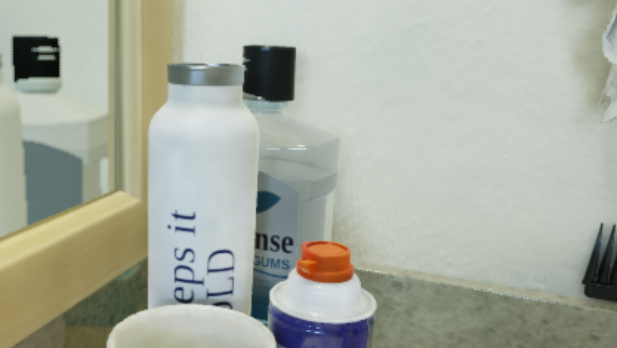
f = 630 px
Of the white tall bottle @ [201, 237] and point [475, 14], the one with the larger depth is point [475, 14].
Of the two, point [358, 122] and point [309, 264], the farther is point [358, 122].
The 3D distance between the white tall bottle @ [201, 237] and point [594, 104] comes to 0.31 m.
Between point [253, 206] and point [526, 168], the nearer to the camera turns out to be point [253, 206].
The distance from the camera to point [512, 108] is 0.52 m.
